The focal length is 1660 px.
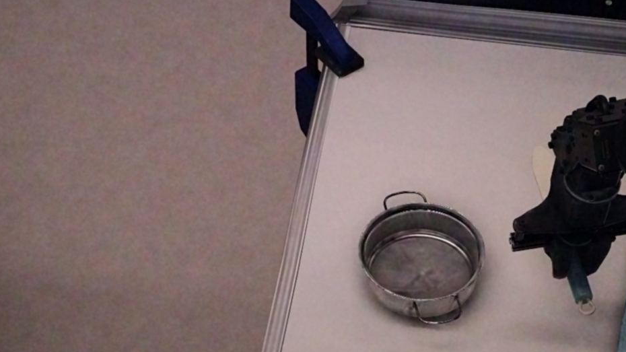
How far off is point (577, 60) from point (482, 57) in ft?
0.273

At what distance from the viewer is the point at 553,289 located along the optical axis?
1287mm

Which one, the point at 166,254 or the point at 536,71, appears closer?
the point at 536,71

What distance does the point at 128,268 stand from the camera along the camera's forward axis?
7.388ft

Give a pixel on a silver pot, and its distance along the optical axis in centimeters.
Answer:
(402, 276), 129.5 centimeters

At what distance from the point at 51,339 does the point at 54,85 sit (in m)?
0.477

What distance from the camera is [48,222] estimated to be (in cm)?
230.9

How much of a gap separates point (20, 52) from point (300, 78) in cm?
111.4

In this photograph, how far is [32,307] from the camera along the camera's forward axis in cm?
220.8

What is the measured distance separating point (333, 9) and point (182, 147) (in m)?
0.369

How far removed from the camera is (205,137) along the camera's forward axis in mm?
2417

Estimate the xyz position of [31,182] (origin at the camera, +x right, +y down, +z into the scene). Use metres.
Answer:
(-0.400, 0.009, 2.361)

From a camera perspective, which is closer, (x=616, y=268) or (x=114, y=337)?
(x=616, y=268)

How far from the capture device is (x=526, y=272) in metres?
1.298

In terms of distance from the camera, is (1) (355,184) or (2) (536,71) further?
(2) (536,71)

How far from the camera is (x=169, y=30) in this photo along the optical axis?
2.572 meters

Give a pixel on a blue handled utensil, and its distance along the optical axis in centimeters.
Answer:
(581,296), 120.3 centimeters

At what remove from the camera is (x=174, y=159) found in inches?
94.04

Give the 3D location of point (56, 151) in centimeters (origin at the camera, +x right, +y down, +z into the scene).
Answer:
(-37.2, -3.5, 240.0)
